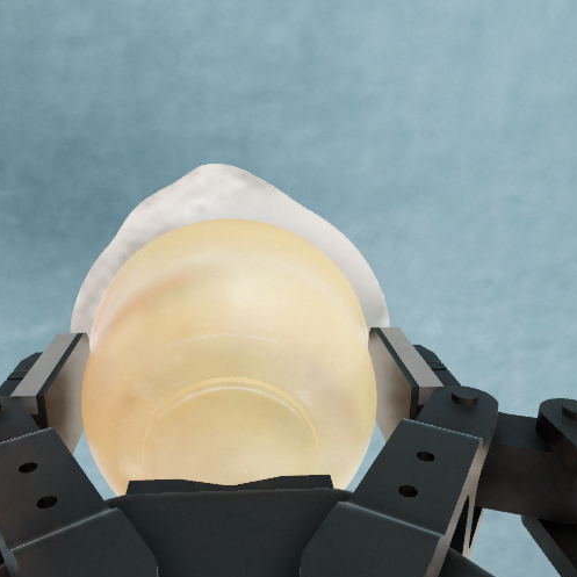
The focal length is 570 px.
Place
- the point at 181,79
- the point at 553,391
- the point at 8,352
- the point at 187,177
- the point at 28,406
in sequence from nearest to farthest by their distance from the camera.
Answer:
the point at 28,406 < the point at 187,177 < the point at 181,79 < the point at 8,352 < the point at 553,391

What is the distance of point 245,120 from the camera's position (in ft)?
0.942

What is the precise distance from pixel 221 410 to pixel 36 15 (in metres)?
0.240

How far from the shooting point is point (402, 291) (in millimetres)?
323

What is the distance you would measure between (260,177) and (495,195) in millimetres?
125

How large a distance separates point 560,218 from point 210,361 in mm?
269

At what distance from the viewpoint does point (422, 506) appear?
72 mm

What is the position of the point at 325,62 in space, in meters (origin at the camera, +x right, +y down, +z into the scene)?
(0.018, -0.111, 0.283)

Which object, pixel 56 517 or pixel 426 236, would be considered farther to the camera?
pixel 426 236

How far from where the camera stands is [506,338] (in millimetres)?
337

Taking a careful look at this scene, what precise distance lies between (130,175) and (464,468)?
0.249 meters

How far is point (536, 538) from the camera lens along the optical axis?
0.351ft

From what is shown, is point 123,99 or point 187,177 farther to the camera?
point 123,99

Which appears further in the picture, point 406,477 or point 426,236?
point 426,236

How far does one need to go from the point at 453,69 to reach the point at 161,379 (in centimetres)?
24.4

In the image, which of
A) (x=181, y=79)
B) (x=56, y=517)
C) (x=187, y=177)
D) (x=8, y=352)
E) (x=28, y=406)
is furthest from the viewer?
(x=8, y=352)

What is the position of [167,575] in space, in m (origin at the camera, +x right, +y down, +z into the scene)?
(-0.014, 0.034, 0.067)

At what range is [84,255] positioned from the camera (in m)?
0.300

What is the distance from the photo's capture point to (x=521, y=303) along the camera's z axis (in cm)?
33.1

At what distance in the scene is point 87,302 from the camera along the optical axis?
0.155m

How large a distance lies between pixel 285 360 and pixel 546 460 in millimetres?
50

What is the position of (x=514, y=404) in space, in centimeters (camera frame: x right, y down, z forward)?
(13.6, 7.0, 35.1)

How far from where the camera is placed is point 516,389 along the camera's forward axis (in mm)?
348
